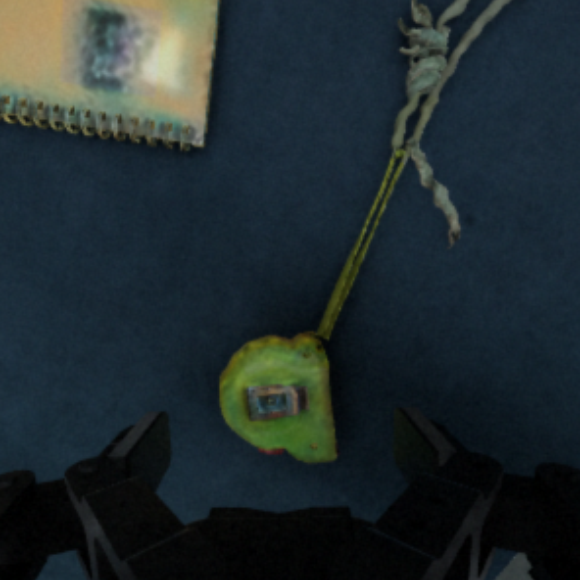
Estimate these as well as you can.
[request] camera to pixel 210,212 distance pls
Reply in plain English.
[reply] It's 240 mm away.
[request] 500 mm: is pixel 208,96 farther than that from the camera?
[reply] no
[request] Distance of the tape measure at 294,416 relative to pixel 428,20? Reply in plain English.
[reply] Close to 223 mm.
[request] Pixel 24,326 to pixel 210,212, how far? Reply in plain English.
[reply] Close to 143 mm.
[request] camera to the tape measure at 294,416 distance pls
Reply in plain English.
[reply] It's 214 mm away.
